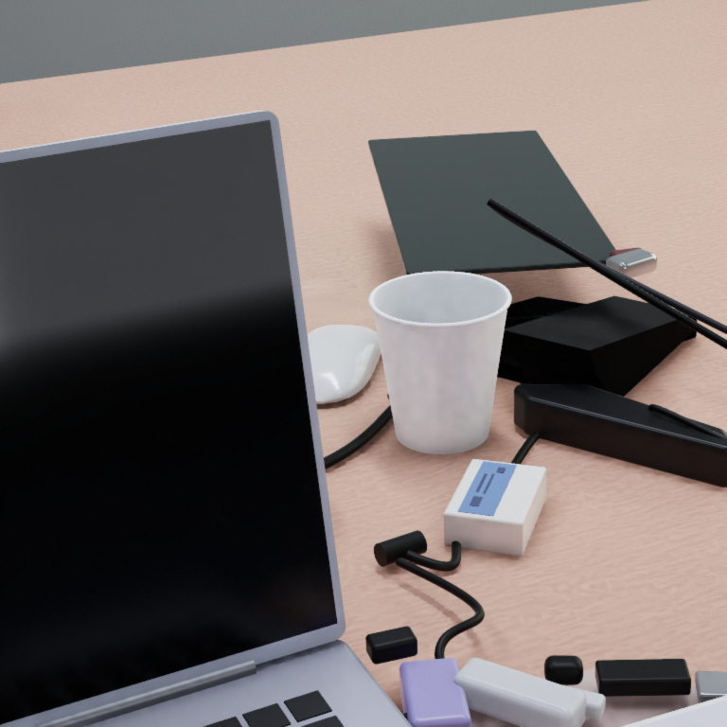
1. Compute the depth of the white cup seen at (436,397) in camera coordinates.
85.9 centimetres
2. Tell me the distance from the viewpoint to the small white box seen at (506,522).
77.0 centimetres
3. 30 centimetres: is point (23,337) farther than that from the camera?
Yes
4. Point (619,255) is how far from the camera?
92.8 centimetres
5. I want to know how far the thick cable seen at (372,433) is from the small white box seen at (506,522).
14.9 centimetres
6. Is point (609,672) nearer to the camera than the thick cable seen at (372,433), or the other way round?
Point (609,672)
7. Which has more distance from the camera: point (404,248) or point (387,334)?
Point (404,248)
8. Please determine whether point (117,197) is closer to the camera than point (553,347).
Yes
